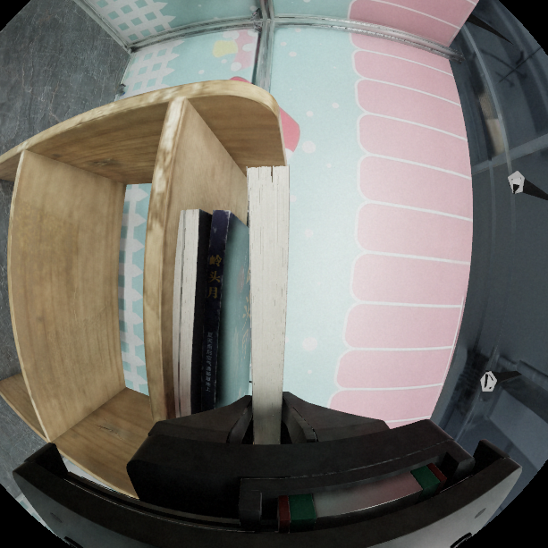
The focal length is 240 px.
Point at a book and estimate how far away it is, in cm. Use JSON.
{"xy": [274, 263], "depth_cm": 7.4}
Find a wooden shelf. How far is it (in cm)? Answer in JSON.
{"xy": [108, 423], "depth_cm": 25.0}
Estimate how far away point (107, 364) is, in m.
0.317
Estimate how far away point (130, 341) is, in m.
0.526
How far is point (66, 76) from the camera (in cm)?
28.5
